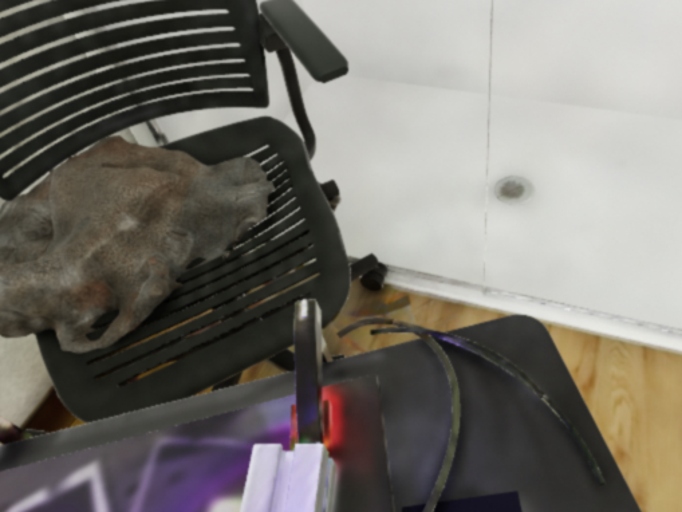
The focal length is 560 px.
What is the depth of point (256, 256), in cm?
80.6
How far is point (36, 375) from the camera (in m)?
1.071
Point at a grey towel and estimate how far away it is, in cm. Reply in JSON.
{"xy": [173, 244], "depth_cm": 81.0}
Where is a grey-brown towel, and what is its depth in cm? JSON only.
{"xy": [105, 229], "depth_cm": 73.3}
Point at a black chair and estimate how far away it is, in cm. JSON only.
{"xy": [196, 357], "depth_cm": 71.0}
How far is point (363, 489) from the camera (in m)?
0.331
